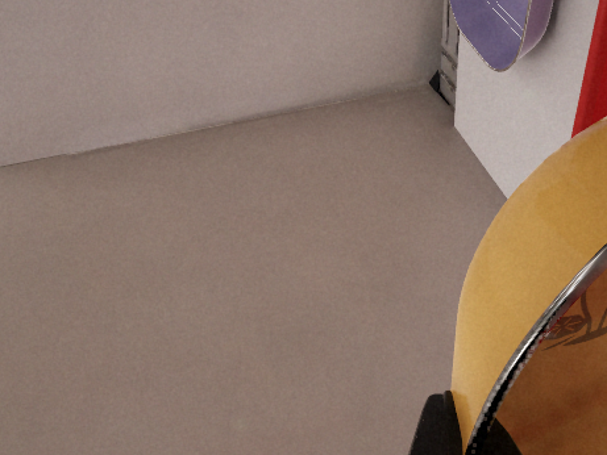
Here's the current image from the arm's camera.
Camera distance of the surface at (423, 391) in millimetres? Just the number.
377
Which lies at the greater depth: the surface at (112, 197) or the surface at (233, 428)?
surface at (112, 197)
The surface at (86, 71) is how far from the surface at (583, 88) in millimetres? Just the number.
515
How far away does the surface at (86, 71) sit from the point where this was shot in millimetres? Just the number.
587
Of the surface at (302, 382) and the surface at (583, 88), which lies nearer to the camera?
surface at (583, 88)
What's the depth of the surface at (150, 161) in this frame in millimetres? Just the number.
623
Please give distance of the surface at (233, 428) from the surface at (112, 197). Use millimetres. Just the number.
300
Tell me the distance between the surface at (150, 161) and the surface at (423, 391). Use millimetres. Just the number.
402
